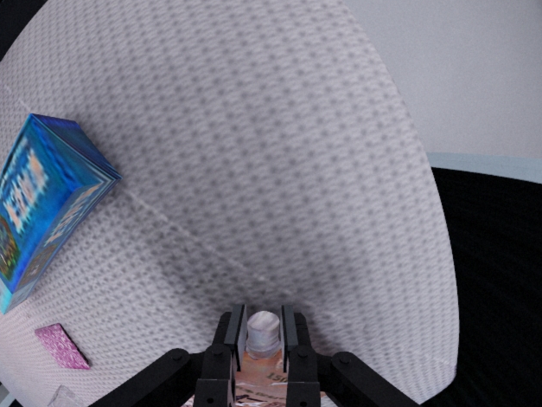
The distance separating the pink patterned rectangle located at (63, 345) and the blue cardboard box located at (60, 167) is roughly 230 millimeters.
The distance separating the spot at (352, 29) and the spot at (343, 84) is roughly 41 millimeters.
The distance separating the spot at (189, 108) and the spot at (332, 384) is roughly 161 millimeters.
The distance separating the spot at (87, 56) and the spot at (146, 62) is roughly 59 millimeters.
